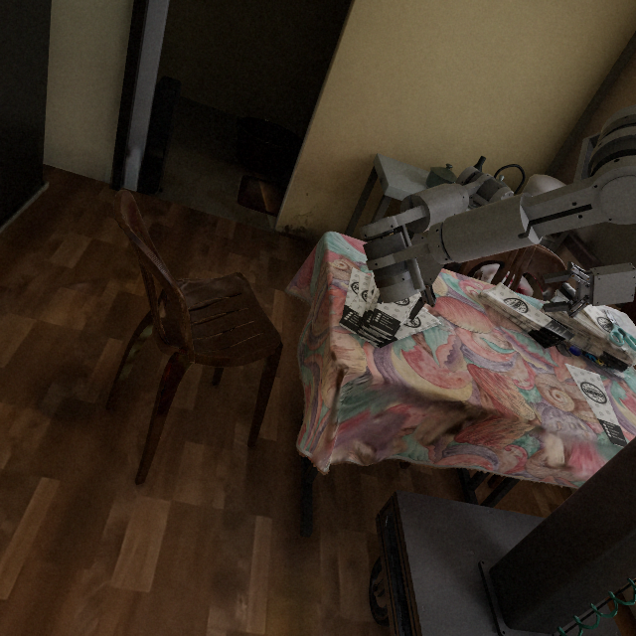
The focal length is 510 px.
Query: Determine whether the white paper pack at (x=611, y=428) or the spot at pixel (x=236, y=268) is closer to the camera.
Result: That's the white paper pack at (x=611, y=428).
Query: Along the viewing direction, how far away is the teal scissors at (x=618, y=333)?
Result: It's about 1.54 metres away.
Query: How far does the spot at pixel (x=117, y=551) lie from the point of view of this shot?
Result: Somewhere near 1.42 metres.
